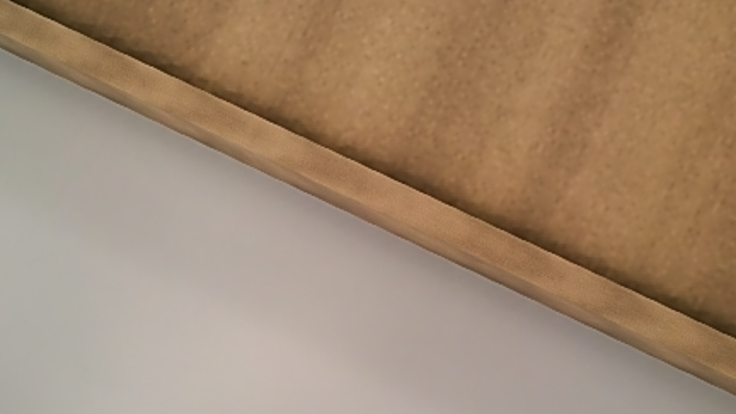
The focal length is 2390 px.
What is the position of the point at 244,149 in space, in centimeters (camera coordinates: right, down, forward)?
(-2.9, -1.3, 55.2)

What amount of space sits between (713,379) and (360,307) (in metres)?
0.085

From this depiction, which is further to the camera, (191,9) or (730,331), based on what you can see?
(191,9)

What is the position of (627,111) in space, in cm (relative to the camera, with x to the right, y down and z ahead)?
(6.0, -2.2, 55.5)

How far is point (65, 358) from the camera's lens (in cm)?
57.2

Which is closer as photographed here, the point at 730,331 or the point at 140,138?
the point at 730,331

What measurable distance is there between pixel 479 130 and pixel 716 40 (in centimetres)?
5.9

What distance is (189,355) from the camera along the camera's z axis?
1.861 ft

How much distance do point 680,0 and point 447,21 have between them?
0.055m

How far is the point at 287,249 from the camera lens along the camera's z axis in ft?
1.868

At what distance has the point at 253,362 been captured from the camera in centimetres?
56.4

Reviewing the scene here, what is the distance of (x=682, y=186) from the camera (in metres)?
0.548

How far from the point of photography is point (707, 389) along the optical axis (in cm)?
54.5

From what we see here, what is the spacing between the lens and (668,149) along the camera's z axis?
551 mm

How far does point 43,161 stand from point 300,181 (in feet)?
0.228

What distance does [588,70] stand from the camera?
55.9 centimetres

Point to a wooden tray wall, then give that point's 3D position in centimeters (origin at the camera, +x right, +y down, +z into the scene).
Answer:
[590, 304], at (4.9, 2.1, 52.8)
